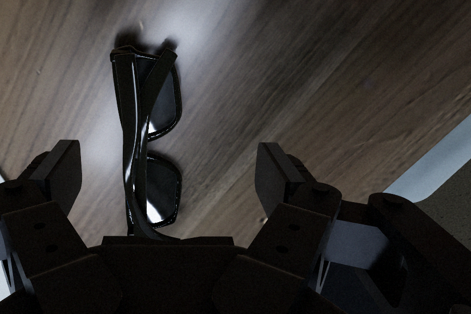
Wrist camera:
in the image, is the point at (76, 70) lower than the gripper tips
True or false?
False.
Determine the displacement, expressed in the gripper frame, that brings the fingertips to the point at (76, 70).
Left 5.8 cm, up 2.2 cm, forward 8.7 cm.
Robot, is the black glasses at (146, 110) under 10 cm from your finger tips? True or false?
True.
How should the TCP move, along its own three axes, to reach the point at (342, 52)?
Right 10.5 cm, up 3.3 cm, forward 8.4 cm.
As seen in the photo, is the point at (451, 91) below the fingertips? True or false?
False.
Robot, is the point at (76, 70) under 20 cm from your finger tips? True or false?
True.
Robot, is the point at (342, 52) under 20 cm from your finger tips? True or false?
True.
